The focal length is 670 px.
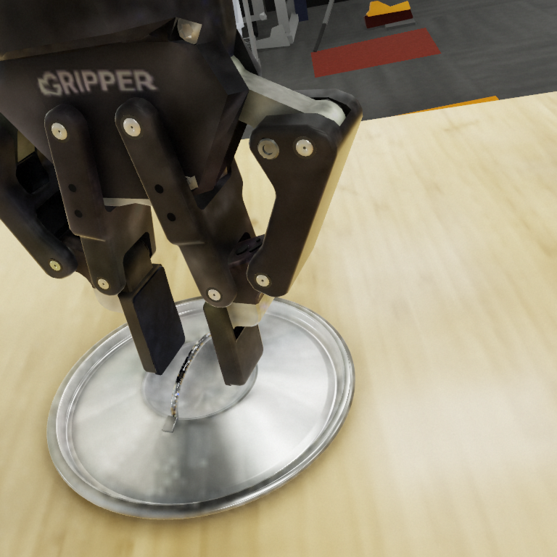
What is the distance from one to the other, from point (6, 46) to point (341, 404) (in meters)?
0.160

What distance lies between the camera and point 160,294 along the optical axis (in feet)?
0.809

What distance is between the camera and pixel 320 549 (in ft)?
0.669

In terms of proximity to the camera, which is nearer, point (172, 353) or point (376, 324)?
point (172, 353)

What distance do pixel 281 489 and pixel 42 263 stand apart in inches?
4.45

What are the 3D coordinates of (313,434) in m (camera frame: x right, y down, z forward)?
(0.013, 0.056, 0.241)

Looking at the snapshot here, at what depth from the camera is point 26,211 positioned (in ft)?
0.733

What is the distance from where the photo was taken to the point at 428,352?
269mm

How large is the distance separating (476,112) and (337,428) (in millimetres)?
301

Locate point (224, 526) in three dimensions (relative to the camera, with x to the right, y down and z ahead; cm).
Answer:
(-1.7, 8.0, 21.6)

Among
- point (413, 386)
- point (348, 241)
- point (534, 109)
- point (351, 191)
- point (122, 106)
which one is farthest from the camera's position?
point (534, 109)

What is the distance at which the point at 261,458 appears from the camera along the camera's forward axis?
233 mm

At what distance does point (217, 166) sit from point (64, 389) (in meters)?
0.133

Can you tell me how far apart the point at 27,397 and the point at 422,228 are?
0.678 ft

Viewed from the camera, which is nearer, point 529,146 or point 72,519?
point 72,519

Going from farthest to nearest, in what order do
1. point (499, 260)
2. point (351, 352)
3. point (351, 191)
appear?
point (351, 191)
point (499, 260)
point (351, 352)

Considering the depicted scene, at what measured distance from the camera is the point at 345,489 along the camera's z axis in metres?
0.221

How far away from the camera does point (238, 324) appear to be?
0.223m

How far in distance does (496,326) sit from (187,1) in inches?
7.20

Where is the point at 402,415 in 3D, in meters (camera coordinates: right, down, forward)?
(0.045, 0.050, 0.243)

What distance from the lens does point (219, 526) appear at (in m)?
0.216

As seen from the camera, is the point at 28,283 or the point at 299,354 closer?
the point at 299,354

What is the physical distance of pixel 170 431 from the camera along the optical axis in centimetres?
24.2
